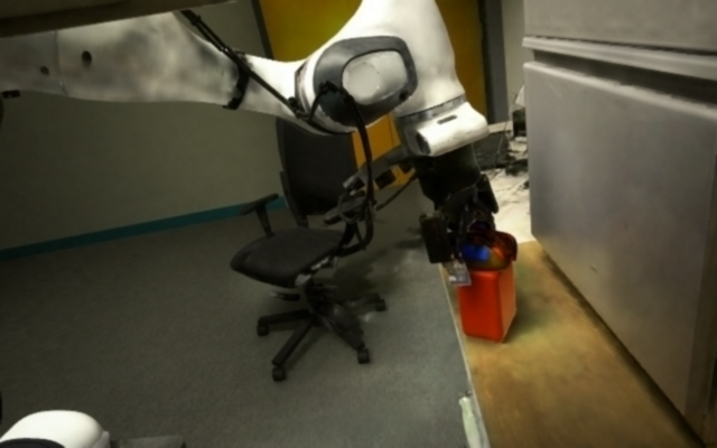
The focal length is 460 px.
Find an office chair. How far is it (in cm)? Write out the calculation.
Location: (303, 162)
Edges: (231, 258), (373, 229)
Apparent size = √((373 - 231)² + (258 - 229)²) = 145 px
Real size ≈ 64.8 cm
Distance from the camera = focal length · real size / apparent size = 460 · 64.8 / 145 = 205.6 cm
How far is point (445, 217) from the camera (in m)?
0.524
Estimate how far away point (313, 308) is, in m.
2.099
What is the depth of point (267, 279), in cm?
182.2
